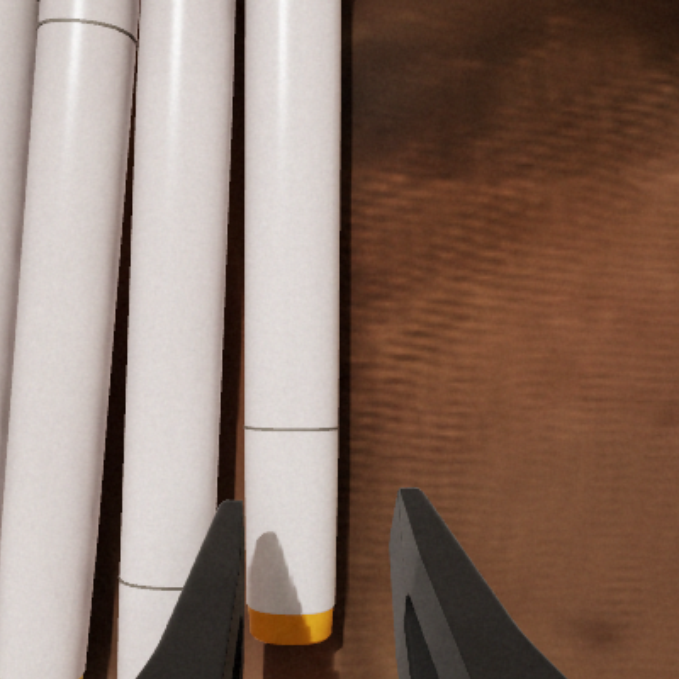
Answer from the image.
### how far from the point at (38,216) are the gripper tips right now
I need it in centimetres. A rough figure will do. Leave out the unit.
7

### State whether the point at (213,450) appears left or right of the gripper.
left

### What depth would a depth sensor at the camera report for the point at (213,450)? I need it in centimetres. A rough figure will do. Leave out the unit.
14

